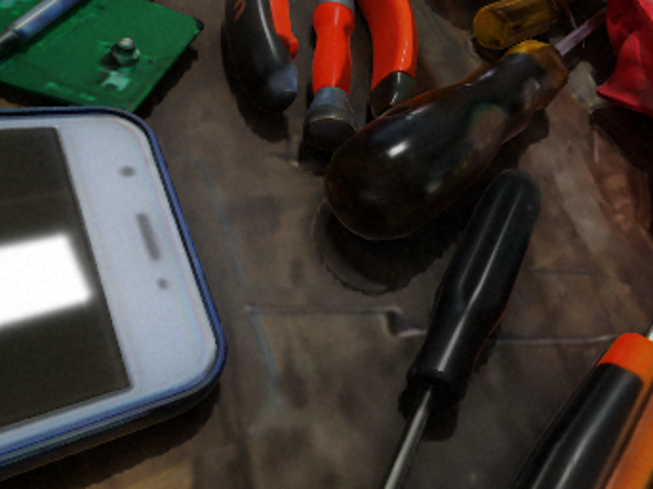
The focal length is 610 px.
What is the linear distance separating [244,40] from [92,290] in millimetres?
83

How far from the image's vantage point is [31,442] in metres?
0.146

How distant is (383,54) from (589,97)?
0.344 ft

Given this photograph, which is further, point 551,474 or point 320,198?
point 320,198

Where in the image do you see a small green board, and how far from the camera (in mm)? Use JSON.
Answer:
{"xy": [117, 37], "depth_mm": 204}

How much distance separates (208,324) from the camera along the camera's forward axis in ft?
0.540

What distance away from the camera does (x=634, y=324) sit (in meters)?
0.202

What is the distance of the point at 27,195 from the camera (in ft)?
0.556

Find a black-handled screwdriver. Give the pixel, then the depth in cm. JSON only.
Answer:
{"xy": [494, 263], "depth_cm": 17.7}

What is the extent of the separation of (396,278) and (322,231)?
1.00 inches

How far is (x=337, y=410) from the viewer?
0.171 m

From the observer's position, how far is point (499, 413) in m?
0.177

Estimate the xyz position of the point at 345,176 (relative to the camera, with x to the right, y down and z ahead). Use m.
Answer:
(0.007, -0.019, 0.176)

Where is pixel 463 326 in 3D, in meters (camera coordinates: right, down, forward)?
(0.037, 0.022, 0.169)

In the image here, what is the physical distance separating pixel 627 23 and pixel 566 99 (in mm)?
49

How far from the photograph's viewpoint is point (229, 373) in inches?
6.72

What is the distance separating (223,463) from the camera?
161mm
